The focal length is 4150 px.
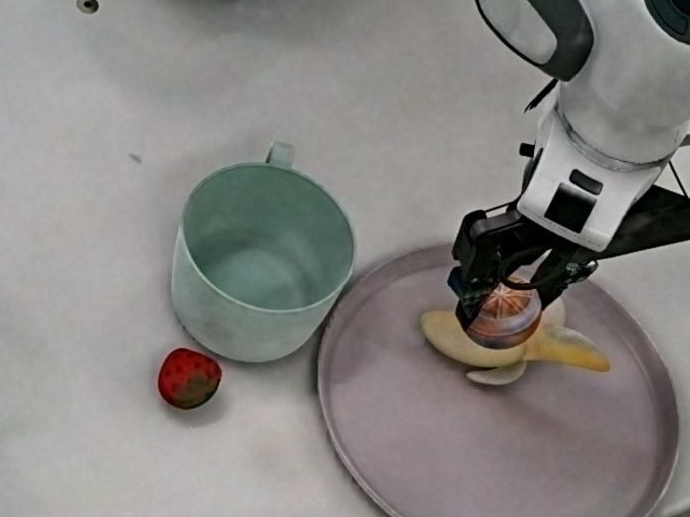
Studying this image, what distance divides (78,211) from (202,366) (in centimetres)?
17.2

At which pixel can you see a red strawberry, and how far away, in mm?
(189, 374), 2881 mm

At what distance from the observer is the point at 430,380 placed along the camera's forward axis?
297.0 centimetres

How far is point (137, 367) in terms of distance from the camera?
2.919m

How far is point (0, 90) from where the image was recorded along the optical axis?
302.1 centimetres

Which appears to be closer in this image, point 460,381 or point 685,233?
point 685,233

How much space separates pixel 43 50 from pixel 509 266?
0.443 metres

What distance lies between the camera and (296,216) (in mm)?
2973

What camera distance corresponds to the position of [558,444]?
2.968 meters

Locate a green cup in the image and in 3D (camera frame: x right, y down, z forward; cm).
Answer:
(297, 234), at (-3.4, -1.7, 298.2)

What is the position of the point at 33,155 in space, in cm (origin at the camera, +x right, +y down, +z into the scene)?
(-22.5, -7.5, 299.7)

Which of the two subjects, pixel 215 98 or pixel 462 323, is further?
pixel 215 98

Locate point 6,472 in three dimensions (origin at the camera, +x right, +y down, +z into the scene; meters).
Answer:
(-0.232, 0.147, 2.846)

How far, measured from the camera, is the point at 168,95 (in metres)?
3.056

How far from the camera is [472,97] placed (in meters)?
3.127

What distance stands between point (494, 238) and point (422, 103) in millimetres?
367

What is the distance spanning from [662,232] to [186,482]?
398mm

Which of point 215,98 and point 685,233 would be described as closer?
point 685,233

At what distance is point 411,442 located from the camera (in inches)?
115.64
